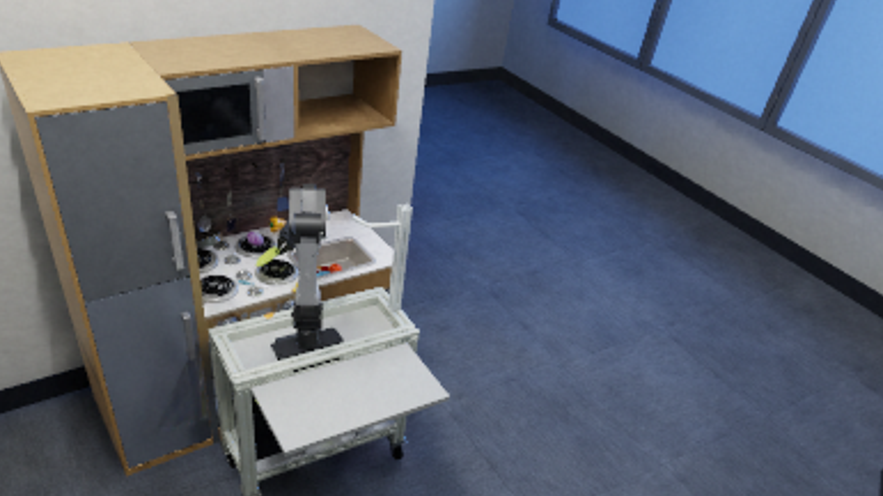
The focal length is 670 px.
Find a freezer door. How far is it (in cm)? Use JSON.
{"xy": [141, 228], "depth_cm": 171.5}
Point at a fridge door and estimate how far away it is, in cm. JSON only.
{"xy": [170, 375], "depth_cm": 205.7}
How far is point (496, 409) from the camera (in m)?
2.616
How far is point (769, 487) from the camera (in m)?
2.456
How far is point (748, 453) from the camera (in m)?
2.578
